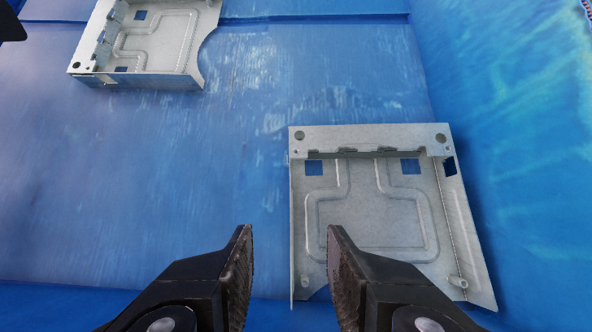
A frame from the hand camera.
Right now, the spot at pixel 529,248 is 0.126 m from the gripper tips.
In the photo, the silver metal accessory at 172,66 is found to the left of the gripper.
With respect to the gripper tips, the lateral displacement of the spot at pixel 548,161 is 0.130 m to the right.
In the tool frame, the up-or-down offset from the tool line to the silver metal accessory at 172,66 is 0.118 m up.
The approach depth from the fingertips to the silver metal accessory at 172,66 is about 0.126 m.
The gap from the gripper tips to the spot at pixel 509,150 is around 0.140 m.
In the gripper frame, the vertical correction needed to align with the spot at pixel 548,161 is 0.033 m up.
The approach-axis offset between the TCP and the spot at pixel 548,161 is 0.023 m.
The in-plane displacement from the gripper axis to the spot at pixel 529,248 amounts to 0.124 m to the right and 0.012 m down.
